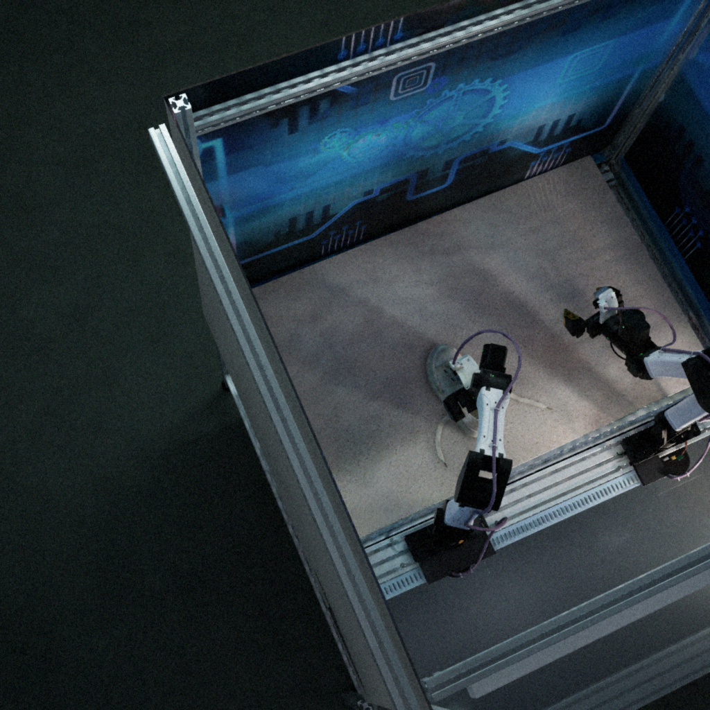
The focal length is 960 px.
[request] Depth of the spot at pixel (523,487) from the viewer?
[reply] 2.38 meters
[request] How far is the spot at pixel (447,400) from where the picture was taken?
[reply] 2.25 meters
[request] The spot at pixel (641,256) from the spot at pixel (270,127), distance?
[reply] 1.23 meters
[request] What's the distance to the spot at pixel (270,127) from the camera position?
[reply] 1.83 meters
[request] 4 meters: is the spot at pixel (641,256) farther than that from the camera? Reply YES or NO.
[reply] NO
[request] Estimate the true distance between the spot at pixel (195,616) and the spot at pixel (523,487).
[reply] 1.18 meters
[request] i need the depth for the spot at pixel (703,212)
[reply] 2.46 meters
